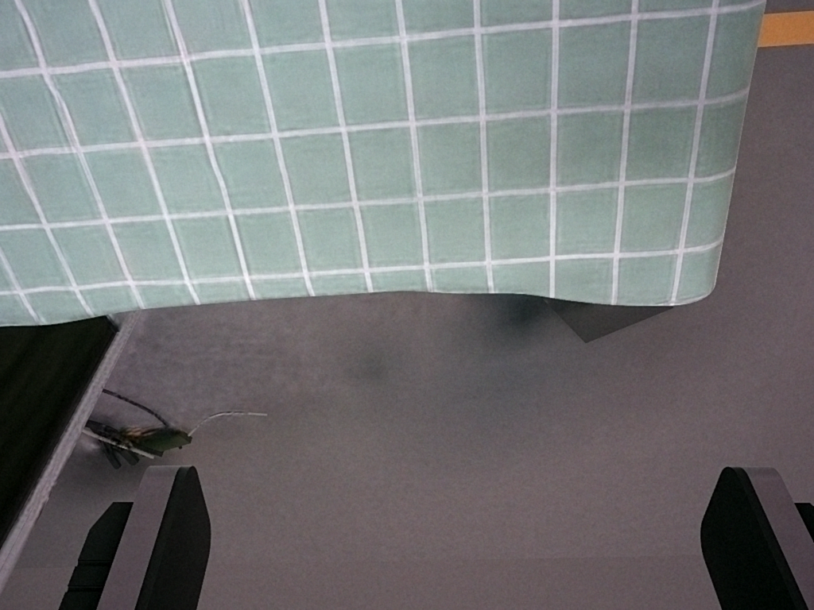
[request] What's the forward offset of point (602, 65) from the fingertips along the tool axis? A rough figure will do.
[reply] About 30 cm along the axis.
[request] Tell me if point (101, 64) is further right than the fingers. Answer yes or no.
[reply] no
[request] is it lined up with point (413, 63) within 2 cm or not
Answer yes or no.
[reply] no
